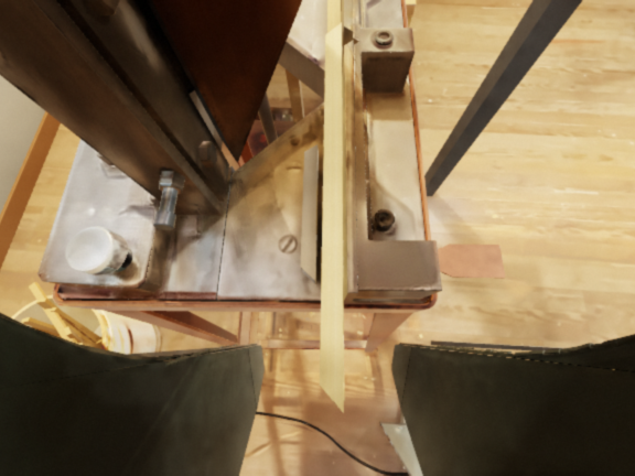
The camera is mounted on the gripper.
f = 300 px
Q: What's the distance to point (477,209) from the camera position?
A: Approx. 1206 mm.
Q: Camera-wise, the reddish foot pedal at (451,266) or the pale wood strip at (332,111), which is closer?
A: The pale wood strip.
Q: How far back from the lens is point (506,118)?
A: Approx. 1341 mm.
